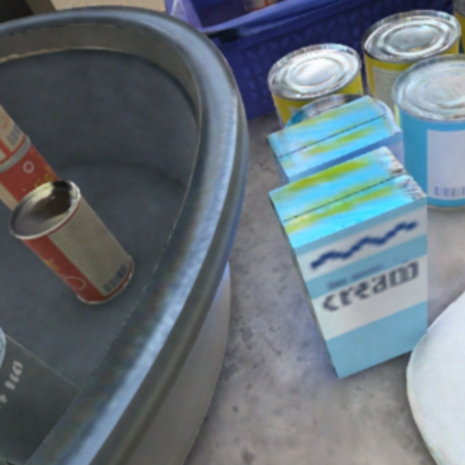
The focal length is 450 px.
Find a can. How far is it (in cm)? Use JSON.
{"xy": [441, 134], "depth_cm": 28.5}
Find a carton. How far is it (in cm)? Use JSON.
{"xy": [338, 215], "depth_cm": 18.4}
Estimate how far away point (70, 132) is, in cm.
47.3
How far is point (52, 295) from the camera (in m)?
0.371
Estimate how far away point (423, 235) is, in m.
0.196
